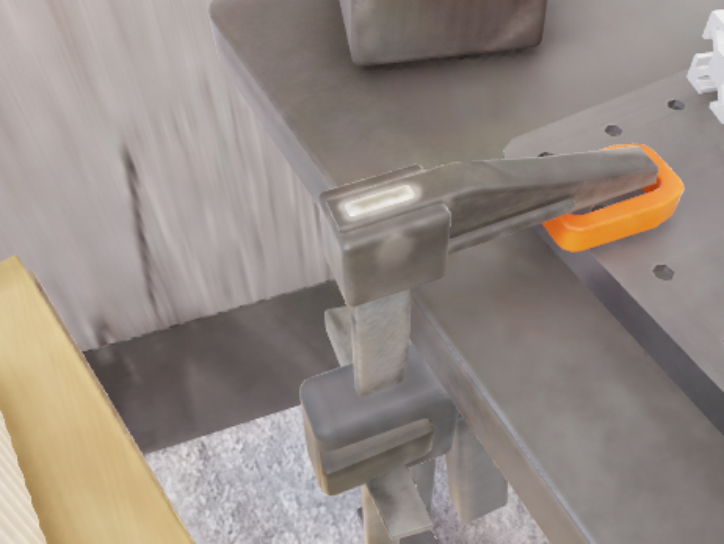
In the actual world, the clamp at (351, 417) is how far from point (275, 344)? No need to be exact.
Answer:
Estimated: 0.66 m.
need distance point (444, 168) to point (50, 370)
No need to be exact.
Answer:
About 0.21 m.
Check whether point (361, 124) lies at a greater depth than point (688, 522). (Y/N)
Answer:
Y
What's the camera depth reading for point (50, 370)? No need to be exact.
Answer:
Roughly 0.31 m from the viewpoint.
